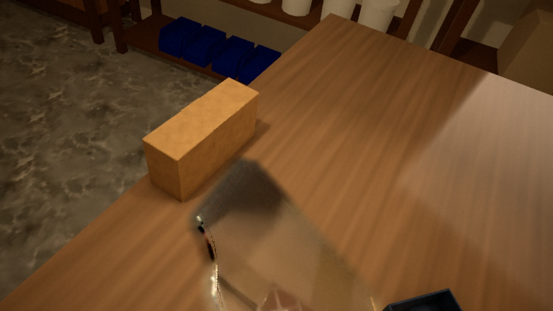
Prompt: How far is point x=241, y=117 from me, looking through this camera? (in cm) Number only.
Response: 55.6

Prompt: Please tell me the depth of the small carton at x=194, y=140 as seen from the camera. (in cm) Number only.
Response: 47.7

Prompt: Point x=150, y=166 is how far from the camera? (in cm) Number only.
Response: 50.1

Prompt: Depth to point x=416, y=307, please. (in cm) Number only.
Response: 45.8

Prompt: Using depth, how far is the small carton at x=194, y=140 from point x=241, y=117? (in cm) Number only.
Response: 10.5

